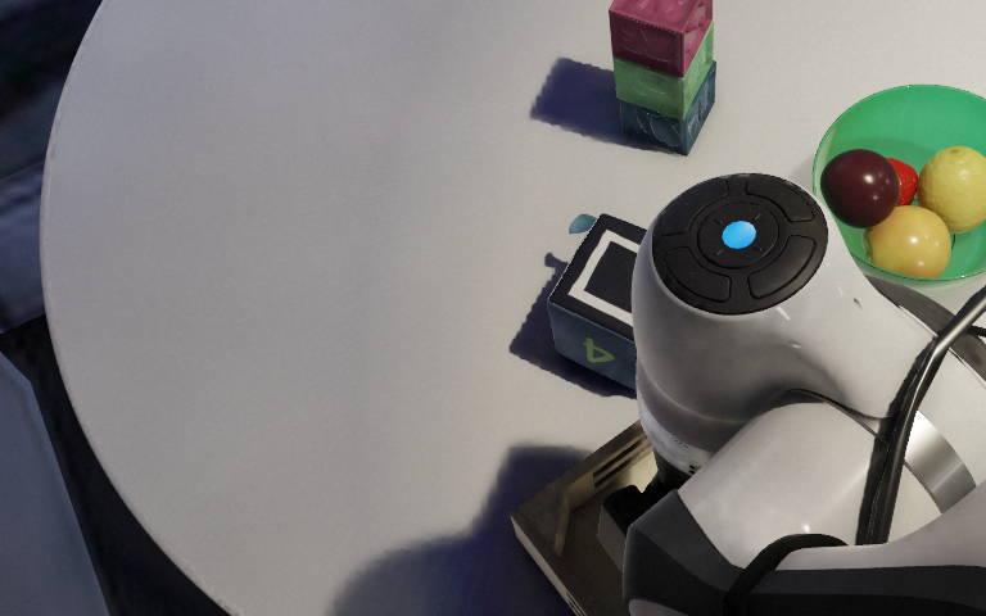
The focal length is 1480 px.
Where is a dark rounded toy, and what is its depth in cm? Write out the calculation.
Position in the image: (872, 190)
Endpoints: (843, 152), (879, 224)
Span in the image = √((879 − 843)² + (224 − 152)²) = 80 px
True span ≈ 5.5 cm
Distance from the camera = focal length × true span ÷ span in the image = 1480 × 5.5 ÷ 80 = 101.8 cm
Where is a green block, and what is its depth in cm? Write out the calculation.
Position in the image: (669, 100)
Endpoints: (617, 98), (711, 65)
Span in the image = √((711 − 617)² + (98 − 65)²) = 100 px
True span ≈ 7.2 cm
Distance from the camera = focal length × true span ÷ span in the image = 1480 × 7.2 ÷ 100 = 106.6 cm
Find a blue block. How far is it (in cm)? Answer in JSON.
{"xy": [643, 130], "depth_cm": 111.8}
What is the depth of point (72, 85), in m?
1.209
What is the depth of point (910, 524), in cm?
58.0
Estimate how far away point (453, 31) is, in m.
1.190
